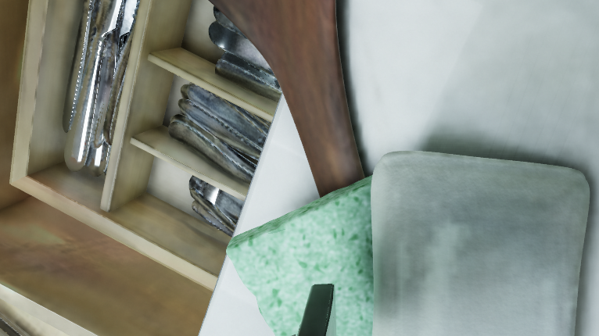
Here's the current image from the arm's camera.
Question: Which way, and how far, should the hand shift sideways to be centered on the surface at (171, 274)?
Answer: left 208mm

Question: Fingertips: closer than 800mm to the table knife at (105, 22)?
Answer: yes

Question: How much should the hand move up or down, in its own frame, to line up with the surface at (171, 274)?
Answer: down 112mm

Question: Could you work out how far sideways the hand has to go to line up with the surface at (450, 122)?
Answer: left 4mm

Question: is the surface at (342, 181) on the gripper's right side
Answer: no

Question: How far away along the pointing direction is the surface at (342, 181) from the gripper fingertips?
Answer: about 21mm

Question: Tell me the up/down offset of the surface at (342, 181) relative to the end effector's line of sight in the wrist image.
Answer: up 33mm

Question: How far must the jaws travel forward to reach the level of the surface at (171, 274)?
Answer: about 285mm

